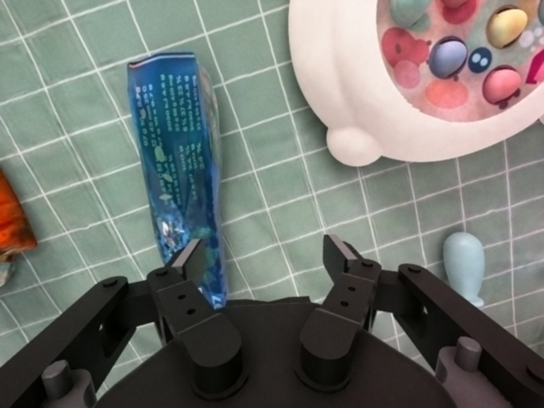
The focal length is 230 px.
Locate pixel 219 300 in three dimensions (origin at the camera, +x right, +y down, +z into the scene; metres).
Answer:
(-0.048, 0.087, 0.205)

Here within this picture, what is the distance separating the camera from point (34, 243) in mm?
211

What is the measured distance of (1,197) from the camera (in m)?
0.189

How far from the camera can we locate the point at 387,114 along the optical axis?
0.164 m

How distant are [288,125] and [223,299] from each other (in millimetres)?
169

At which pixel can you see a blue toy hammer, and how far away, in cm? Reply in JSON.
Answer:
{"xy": [463, 248], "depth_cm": 21.4}

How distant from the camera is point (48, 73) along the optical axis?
18.3cm

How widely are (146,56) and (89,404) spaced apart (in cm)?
22.0

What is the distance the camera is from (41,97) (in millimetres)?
186

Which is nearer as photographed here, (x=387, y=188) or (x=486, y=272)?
(x=387, y=188)

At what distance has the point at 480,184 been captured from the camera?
0.745 feet

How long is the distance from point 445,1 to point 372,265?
175 millimetres

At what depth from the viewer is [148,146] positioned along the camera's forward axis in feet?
0.517

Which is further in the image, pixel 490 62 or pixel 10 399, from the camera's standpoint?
pixel 490 62

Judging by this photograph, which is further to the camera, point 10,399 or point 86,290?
point 86,290

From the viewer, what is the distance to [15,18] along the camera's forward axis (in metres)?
0.175

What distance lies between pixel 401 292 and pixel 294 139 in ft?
0.496

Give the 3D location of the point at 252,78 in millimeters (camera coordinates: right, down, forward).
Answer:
(-17, -107, 194)
